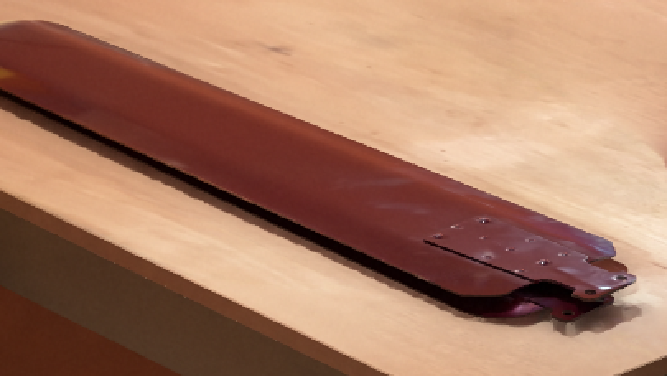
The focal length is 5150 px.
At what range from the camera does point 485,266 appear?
2.744m

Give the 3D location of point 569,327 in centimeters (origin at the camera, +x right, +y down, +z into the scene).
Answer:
(12.4, 7.4, 271.7)

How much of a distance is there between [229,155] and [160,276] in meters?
0.123

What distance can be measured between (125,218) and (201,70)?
226mm

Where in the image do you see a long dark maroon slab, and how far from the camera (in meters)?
(481, 238), 2.774 meters

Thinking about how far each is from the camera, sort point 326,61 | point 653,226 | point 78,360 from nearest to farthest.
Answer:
point 653,226 < point 326,61 < point 78,360

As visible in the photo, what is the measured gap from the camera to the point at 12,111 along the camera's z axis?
2959 millimetres

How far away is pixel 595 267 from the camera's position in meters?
2.744

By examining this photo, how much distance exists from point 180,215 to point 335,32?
11.71 inches

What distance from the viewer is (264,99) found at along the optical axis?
9.815 feet

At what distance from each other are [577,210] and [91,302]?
27.5 centimetres

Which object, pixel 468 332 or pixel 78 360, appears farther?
pixel 78 360

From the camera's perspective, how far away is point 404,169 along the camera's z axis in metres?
2.870

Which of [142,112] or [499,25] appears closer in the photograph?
[142,112]

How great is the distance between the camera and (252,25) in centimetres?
310.0

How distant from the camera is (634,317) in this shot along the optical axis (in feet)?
8.964

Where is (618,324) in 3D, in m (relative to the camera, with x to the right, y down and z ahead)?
(0.151, 0.072, 2.724)

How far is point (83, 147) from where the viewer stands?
114.74 inches
